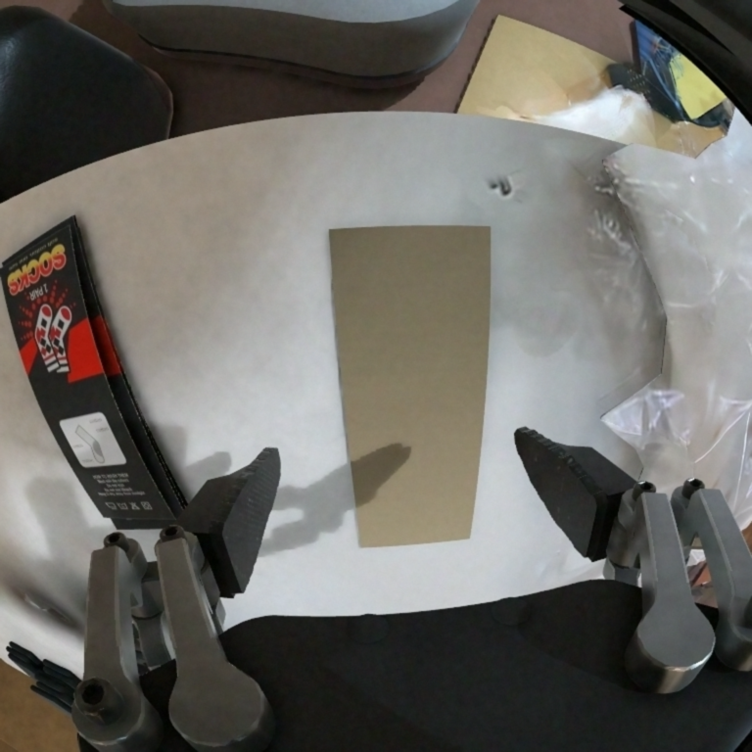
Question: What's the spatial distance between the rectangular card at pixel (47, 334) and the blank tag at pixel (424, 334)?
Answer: 19.0 cm

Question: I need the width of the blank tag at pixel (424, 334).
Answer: 6.6 cm

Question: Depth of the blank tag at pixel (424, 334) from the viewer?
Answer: 16.1 cm

